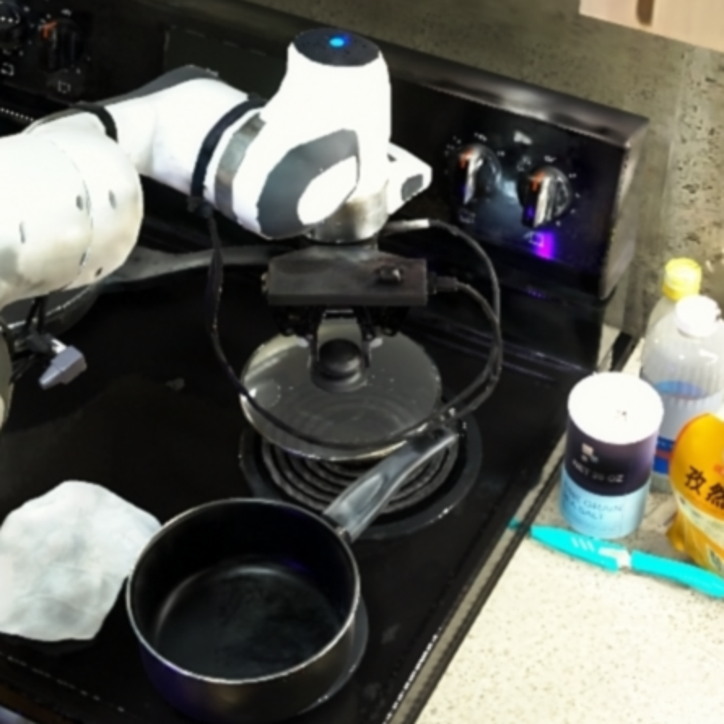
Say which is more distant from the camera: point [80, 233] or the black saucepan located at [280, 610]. the black saucepan located at [280, 610]
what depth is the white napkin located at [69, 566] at about 1.60 metres
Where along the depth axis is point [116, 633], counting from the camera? about 1.54 metres
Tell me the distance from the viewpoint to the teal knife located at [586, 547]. about 1.66 metres
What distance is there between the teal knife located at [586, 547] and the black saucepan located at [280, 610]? about 0.31 metres
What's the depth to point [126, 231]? about 1.20 metres
